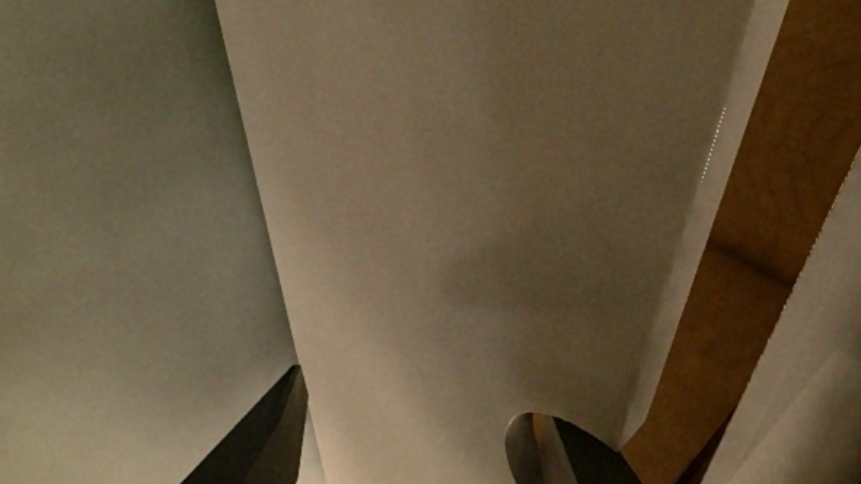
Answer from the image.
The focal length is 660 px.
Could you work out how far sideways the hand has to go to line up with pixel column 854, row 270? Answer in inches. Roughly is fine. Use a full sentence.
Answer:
To line the gripper up with pixel column 854, row 270, it needs to move 3 inches right.
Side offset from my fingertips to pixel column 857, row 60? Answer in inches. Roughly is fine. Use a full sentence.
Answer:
Laterally, pixel column 857, row 60 lies away from the gripper tips by 7 inches right.
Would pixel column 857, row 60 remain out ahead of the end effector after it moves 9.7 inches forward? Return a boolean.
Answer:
False
